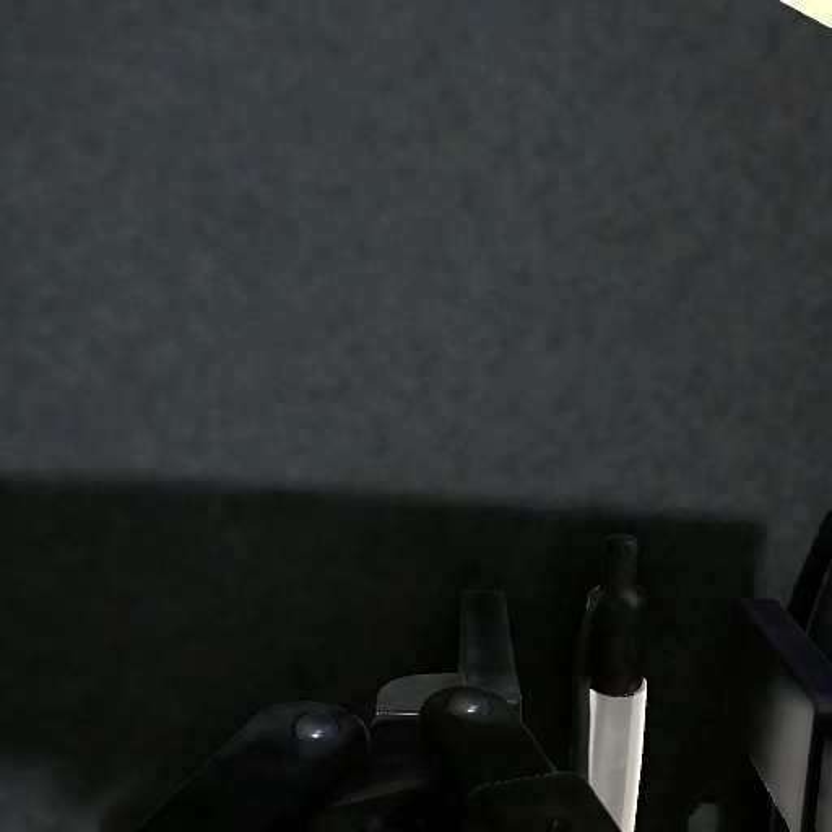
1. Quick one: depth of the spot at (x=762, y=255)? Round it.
17cm.
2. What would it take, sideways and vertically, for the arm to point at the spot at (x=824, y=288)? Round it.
Right by 4cm, up by 6cm.
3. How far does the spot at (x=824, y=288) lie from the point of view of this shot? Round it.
17cm.
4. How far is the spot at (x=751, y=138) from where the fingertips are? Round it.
9cm.
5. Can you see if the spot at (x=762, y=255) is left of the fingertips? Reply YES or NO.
NO.
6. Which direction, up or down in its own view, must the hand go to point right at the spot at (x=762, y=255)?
Up.
